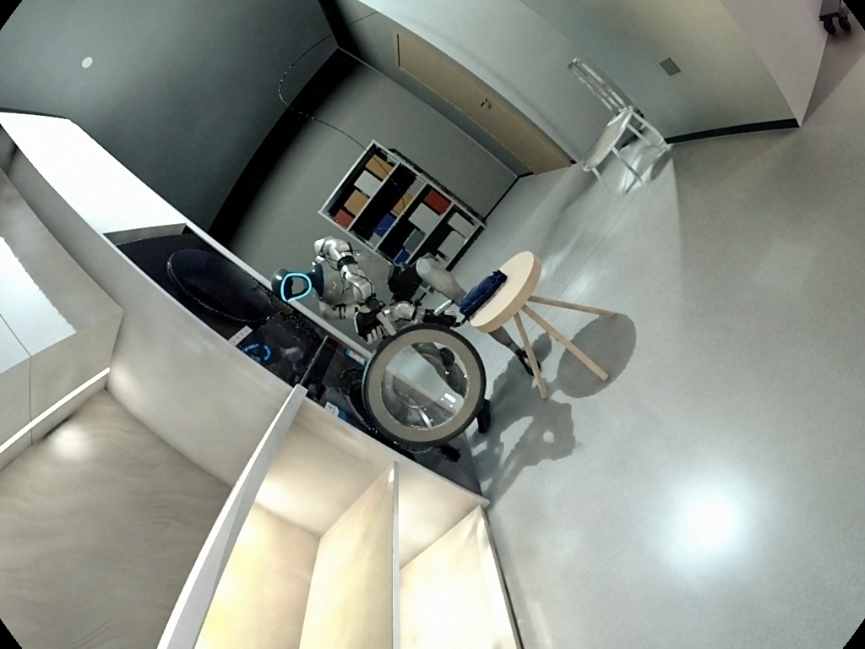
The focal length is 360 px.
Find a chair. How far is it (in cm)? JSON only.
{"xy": [609, 139], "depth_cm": 165.4}
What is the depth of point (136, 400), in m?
1.02
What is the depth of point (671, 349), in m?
0.98
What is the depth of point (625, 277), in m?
1.41
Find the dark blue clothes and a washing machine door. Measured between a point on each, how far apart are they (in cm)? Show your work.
Dark blue clothes: at (485, 290), depth: about 127.9 cm
Washing machine door: at (416, 410), depth: about 123.9 cm
Gap across the image: about 48.9 cm
Depth gap = 127.9 - 123.9 = 4.0 cm
Distance = sqrt(gap across the image^2 + depth gap^2) = sqrt(48.9^2 + 4.0^2) = 49.1 cm
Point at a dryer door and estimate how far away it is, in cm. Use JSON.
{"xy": [217, 288], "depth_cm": 115.8}
